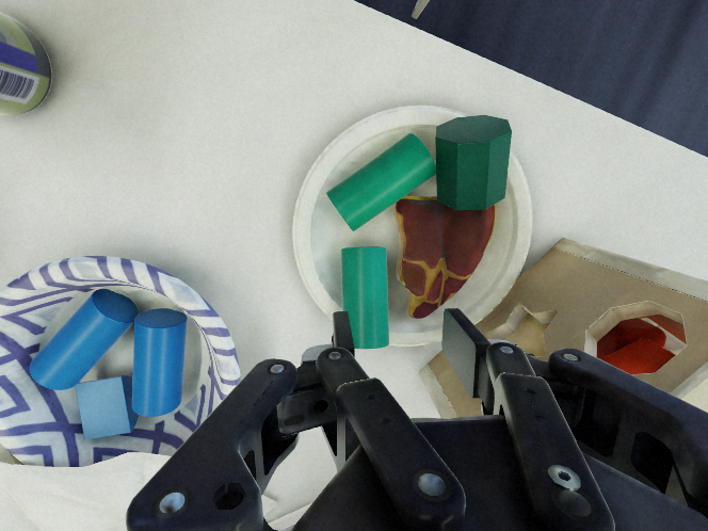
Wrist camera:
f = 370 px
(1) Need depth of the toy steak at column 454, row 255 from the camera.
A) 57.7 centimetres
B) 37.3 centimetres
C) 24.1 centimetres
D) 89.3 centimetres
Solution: C
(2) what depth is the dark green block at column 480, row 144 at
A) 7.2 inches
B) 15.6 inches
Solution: A
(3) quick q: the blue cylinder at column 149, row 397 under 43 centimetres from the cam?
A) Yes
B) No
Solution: A
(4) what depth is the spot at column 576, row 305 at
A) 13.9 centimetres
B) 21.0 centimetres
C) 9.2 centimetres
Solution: B
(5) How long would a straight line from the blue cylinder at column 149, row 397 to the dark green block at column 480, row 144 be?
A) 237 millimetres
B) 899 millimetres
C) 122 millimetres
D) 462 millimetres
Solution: A
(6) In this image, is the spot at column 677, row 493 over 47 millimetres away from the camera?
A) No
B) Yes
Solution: B
